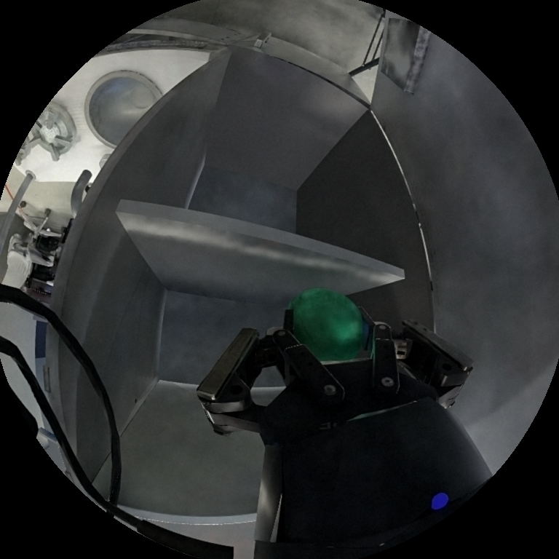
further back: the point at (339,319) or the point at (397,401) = point at (339,319)
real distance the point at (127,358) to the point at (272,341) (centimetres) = 13.3
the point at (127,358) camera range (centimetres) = 13.1
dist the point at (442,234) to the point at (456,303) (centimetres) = 5.7
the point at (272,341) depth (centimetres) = 12.3
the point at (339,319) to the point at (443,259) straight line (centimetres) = 10.3
